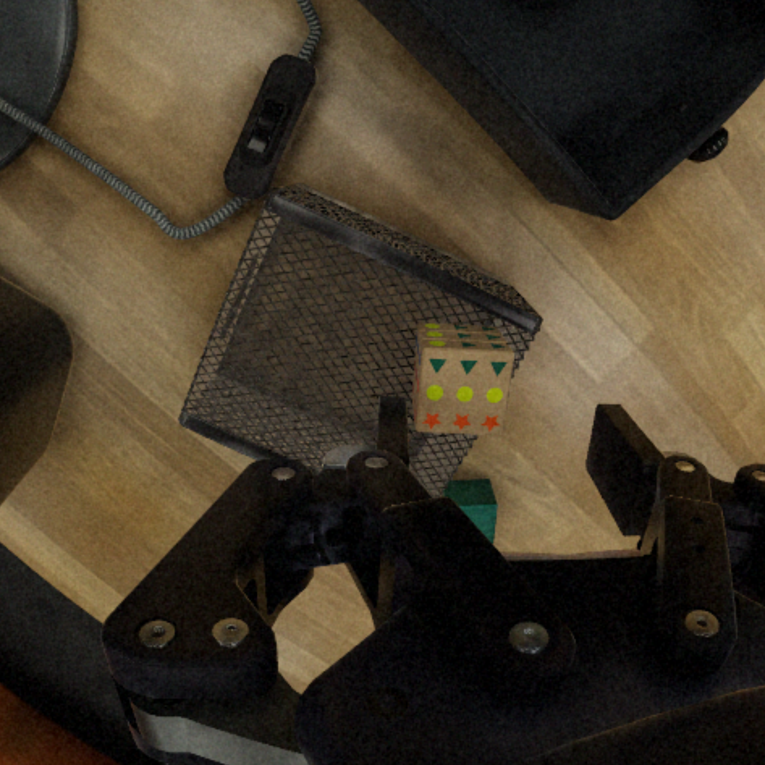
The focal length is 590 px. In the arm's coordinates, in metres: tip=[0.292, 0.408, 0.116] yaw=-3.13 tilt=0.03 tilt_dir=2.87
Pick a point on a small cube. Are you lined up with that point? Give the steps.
Small cube: at (448, 398)
Spot straight below the gripper: (487, 399)
Gap right in the picture ≈ -0.013 m
Gap up in the picture ≈ -0.001 m
Picture right, in the arm's axes = (cos(yaw), sin(yaw)) = (cos(-3.13), sin(-3.13)) = (-1.000, -0.012)
Picture up, in the arm's axes = (-sin(yaw), cos(yaw)) = (0.012, -1.000)
Move = gap right × picture right + gap up × picture up = -0.013 × (-1.000, -0.012) + (-0.001) × (0.012, -1.000) = (0.013, 0.001) m
Target = tip + move = (0.292, 0.408) + (0.013, 0.001) = (0.305, 0.409) m
Distance to move = √(0.013² + 0.001²) = 0.013 m
Lined up (within 0.02 m)? 0.013 < 0.02, so yes
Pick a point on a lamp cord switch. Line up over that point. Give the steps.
Lamp cord switch: at (270, 105)
Spot straight below the gripper: (487, 399)
Gap right in the picture ≈ -0.083 m
Gap up in the picture ≈ 0.094 m
Picture right, in the arm's axes = (cos(yaw), sin(yaw)) = (cos(-3.13), sin(-3.13)) = (-1.000, -0.012)
Picture up, in the arm's axes = (-sin(yaw), cos(yaw)) = (0.012, -1.000)
Move = gap right × picture right + gap up × picture up = -0.083 × (-1.000, -0.012) + 0.094 × (0.012, -1.000) = (0.084, -0.093) m
Target = tip + move = (0.292, 0.408) + (0.084, -0.093) = (0.376, 0.315) m
Distance to move = √(0.084² + (-0.093)²) = 0.125 m
Lined up to begin with (within 0.02 m)? 0.125 ≥ 0.02, so no
